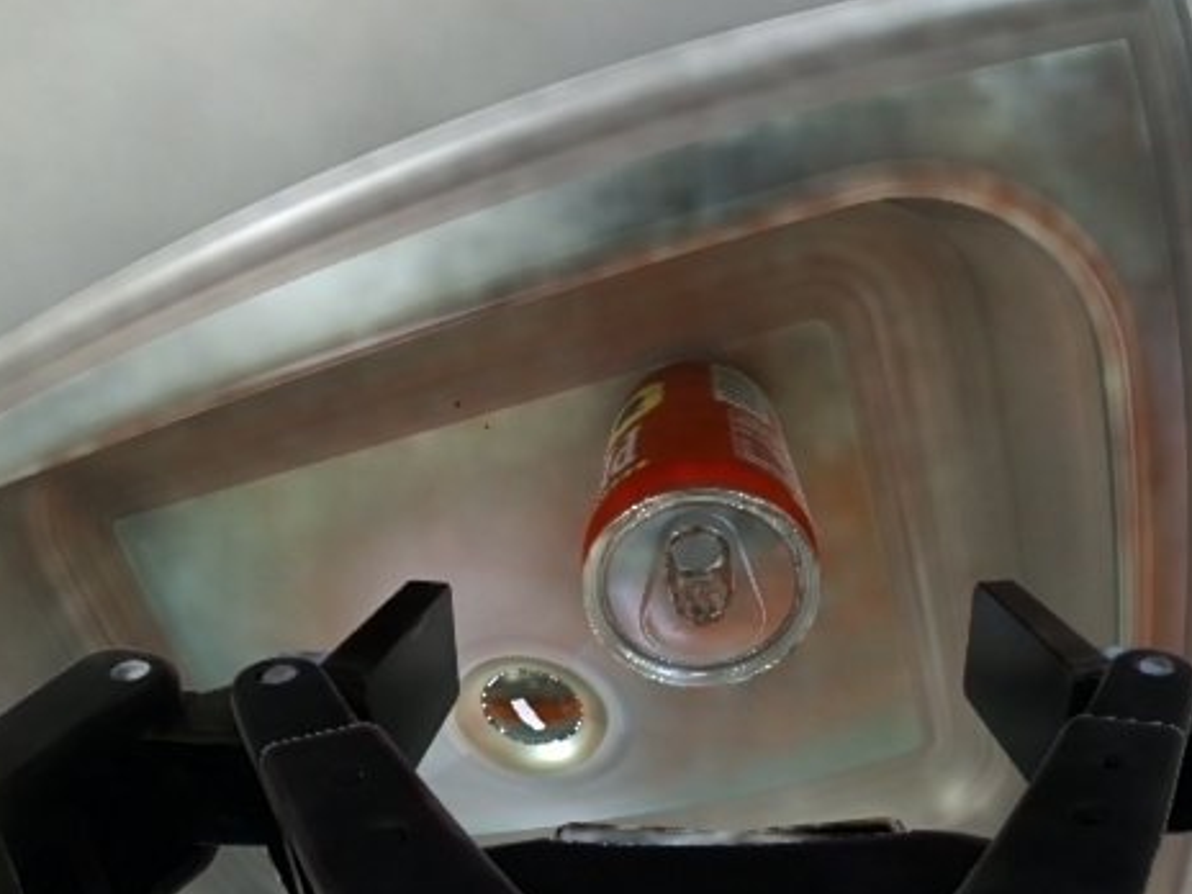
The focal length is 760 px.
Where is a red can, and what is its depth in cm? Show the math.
Position in the image: (689, 587)
Edges: (588, 524), (811, 524)
Size in the image = 811 - 588 = 223 px
Real size ~ 5.1 cm
Depth = focal length * real size / size in the image = 760 * 5.1 / 223 = 17.4 cm
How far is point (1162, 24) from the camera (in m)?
0.123
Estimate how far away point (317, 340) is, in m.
0.139
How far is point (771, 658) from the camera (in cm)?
16.8
